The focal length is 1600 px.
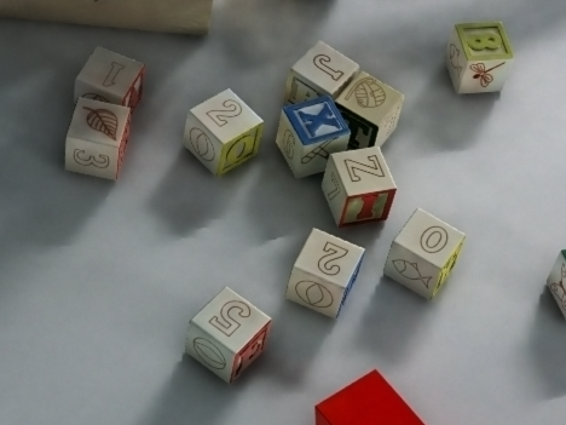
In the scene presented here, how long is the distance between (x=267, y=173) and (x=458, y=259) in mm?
119

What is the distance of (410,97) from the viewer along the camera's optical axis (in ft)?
3.146

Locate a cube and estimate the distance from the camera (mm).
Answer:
(481, 52), 947 mm

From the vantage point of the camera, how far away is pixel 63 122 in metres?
0.911

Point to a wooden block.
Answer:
(99,125)

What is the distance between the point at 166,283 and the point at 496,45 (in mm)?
253

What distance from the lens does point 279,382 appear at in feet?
2.717

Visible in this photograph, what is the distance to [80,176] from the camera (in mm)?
890

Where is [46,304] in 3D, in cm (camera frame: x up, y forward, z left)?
(-4.8, 83.7, 12.4)

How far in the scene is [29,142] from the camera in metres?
0.899

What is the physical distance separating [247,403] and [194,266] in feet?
0.288

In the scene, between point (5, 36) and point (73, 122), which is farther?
point (5, 36)

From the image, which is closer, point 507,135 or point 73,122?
point 73,122

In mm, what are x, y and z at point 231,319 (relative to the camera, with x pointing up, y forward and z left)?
(-54, 810, 26)

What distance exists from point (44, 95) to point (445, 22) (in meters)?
0.257

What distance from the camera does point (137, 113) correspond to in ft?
3.026

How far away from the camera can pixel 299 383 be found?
82.9 cm

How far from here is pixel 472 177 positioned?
3.046 feet

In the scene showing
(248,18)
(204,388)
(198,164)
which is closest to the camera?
(204,388)
